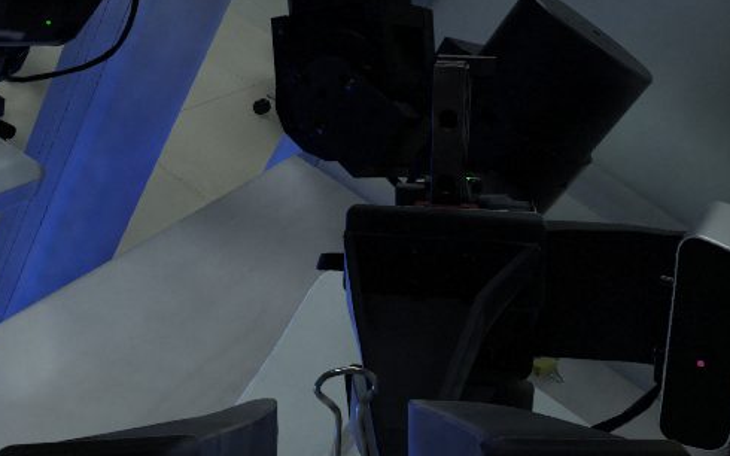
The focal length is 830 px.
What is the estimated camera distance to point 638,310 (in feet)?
0.921

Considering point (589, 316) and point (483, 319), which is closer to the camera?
point (483, 319)

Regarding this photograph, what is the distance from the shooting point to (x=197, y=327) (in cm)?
58.2

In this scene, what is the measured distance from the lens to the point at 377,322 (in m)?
0.244

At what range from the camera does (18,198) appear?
23.24 inches

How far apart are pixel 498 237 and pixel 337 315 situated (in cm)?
33.1

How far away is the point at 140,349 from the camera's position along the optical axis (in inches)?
21.18

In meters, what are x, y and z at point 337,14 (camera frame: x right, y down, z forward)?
(-0.012, -0.096, 0.370)

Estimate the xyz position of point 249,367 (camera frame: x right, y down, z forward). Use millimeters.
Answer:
(-80, 97, 574)

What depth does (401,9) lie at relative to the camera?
36.7 centimetres

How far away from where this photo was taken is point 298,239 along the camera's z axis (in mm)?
739

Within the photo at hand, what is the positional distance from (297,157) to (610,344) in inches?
23.98

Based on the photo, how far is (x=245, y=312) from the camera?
2.036ft

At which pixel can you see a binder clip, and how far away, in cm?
(361, 422), 18.8 cm

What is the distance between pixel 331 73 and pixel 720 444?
0.209 m

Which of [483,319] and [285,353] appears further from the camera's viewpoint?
[285,353]

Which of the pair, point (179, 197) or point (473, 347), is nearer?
point (473, 347)

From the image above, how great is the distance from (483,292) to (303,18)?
0.197 m
